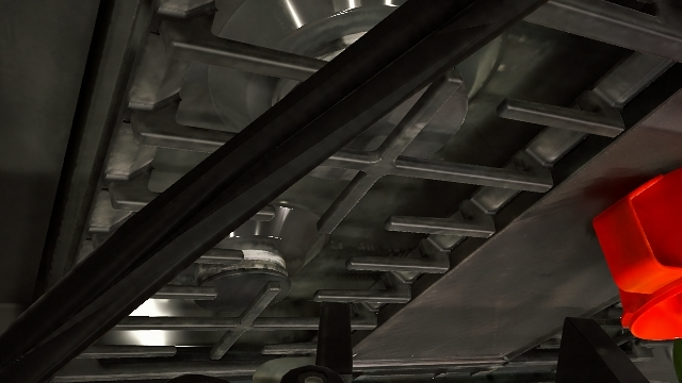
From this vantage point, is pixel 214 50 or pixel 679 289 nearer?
pixel 214 50

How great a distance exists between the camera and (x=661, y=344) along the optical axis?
81.0 centimetres

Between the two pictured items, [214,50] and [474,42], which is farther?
[214,50]

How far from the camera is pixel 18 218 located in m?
0.525

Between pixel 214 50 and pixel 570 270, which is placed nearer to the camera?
pixel 214 50

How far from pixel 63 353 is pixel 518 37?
0.360 metres

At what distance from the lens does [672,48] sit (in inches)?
12.00

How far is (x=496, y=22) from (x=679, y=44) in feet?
0.912

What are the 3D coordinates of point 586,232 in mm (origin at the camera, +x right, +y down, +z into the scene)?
(180, 30, 487)

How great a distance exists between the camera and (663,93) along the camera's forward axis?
34.7 cm

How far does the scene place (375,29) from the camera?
0.234ft

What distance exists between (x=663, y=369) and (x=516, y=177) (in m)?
0.798

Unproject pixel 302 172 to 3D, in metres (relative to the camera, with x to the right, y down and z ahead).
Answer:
(-0.004, -0.002, 0.069)

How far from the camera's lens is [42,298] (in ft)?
0.247

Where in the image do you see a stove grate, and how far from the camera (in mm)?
(597, 106), 359 mm

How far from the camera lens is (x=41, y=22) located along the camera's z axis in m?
0.361

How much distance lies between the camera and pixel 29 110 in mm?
419

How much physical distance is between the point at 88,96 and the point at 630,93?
33.8cm
